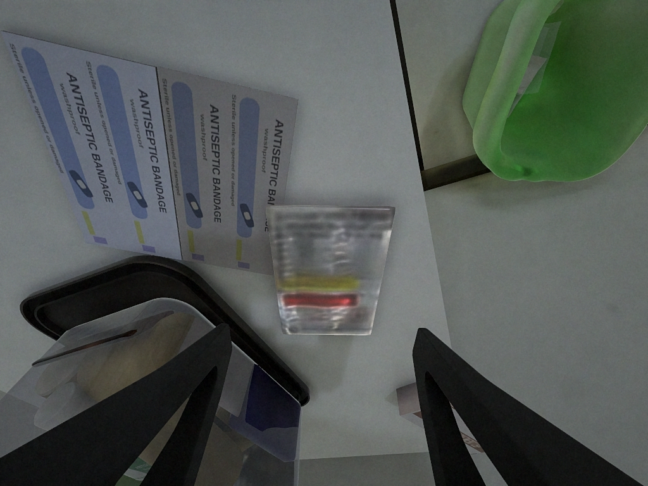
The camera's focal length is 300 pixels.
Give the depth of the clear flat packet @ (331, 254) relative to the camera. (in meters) 0.141
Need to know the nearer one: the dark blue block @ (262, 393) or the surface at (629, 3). dark blue block @ (262, 393)
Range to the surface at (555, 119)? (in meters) 0.618
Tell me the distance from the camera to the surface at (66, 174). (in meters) 0.124
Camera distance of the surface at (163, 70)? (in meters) 0.098
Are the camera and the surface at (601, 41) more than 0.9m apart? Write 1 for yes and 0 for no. 0
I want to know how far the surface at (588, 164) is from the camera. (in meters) 0.531
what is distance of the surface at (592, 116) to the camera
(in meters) 0.546
